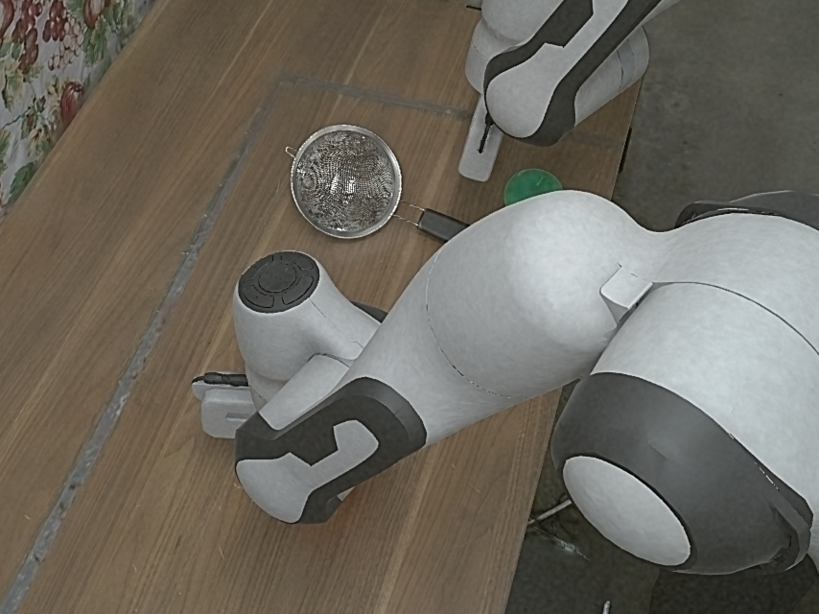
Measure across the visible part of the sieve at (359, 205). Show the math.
Actual span ≈ 12.4 cm
Opposite edges: (330, 235), (398, 165)
Span in the image = √((398 - 330)² + (235 - 165)²) = 98 px
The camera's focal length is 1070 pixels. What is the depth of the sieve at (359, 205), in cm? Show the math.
Depth = focal length · actual span / span in the image = 1070 · 12.4 / 98 = 135.4 cm
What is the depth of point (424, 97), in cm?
148.7
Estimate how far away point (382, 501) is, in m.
1.114
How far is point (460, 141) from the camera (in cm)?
143.0
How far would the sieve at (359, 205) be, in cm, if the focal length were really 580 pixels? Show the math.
Depth = focal length · actual span / span in the image = 580 · 12.4 / 98 = 73.4 cm
